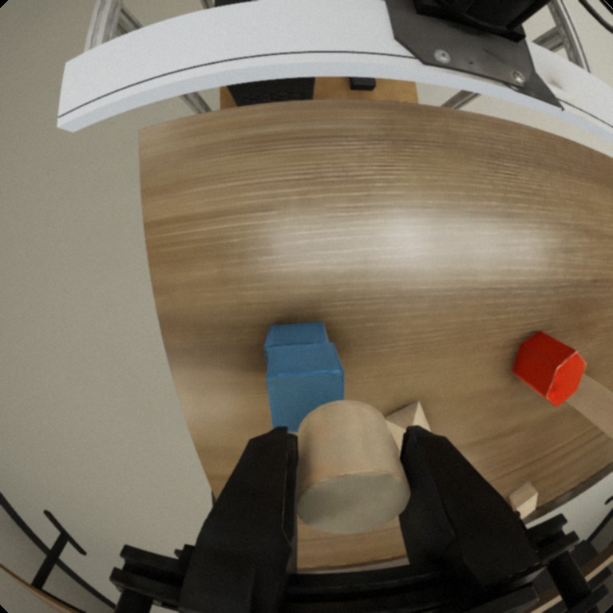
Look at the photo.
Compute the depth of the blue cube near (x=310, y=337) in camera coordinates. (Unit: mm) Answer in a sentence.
That's 139 millimetres.

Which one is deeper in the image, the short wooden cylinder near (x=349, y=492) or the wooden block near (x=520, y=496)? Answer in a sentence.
The wooden block is more distant.

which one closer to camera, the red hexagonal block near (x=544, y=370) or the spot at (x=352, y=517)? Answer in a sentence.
It looks like the spot at (x=352, y=517) is nearer.

